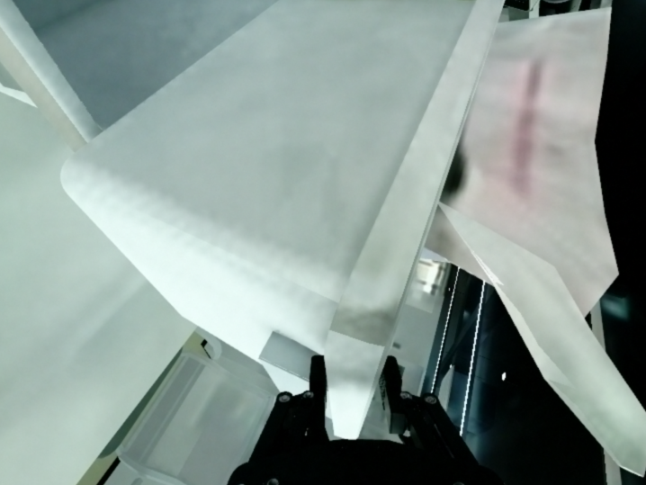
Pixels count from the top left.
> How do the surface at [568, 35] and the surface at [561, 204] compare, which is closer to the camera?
The surface at [561, 204], I think.
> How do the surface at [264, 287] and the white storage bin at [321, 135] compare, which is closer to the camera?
The surface at [264, 287] is closer.
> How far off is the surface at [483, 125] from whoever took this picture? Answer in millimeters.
Maybe 221 millimeters.
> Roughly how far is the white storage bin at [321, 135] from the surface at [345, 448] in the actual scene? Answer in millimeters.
171 millimeters
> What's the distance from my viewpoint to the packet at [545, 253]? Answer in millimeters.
It's about 146 millimeters away.
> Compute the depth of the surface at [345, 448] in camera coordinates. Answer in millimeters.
Roughly 118 millimeters.
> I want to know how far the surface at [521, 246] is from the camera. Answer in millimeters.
150 millimeters or so.
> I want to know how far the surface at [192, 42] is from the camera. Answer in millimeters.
It's roughly 410 millimeters from the lens.
